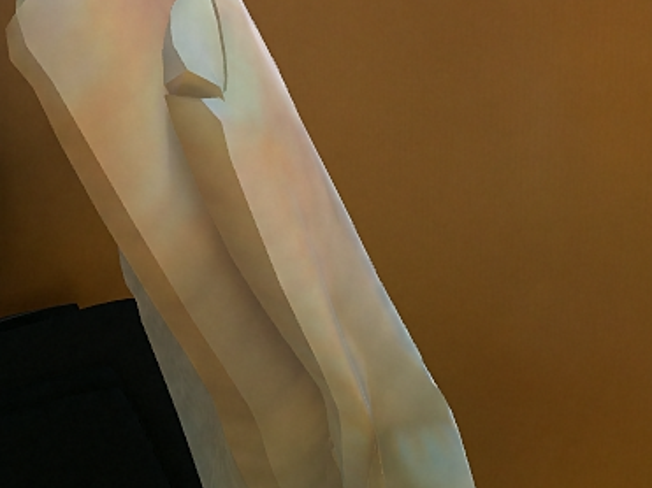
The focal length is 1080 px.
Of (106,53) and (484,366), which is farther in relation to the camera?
(484,366)

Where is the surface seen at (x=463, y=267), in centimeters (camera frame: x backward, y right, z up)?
(-47.9, 6.1, -1.1)

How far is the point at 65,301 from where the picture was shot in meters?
0.406

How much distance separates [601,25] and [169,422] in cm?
27.7

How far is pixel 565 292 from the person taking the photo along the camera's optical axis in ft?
1.660

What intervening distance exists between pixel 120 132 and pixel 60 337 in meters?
0.266

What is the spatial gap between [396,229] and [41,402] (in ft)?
0.607

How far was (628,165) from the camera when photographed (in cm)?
50.8

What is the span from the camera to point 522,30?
469 millimetres

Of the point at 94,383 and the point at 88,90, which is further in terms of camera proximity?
the point at 94,383

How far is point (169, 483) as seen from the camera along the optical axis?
33.0 centimetres

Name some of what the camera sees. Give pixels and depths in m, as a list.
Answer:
- folded white towel [185, 116]: 0.083 m

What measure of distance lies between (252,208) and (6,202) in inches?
12.77

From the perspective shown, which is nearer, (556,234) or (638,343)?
(556,234)

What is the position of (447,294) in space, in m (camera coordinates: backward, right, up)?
(-0.478, 0.054, -0.022)

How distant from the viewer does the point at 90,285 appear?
40.9 centimetres

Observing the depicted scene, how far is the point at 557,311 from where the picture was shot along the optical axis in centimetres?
50.6

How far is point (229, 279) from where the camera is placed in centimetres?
9.0
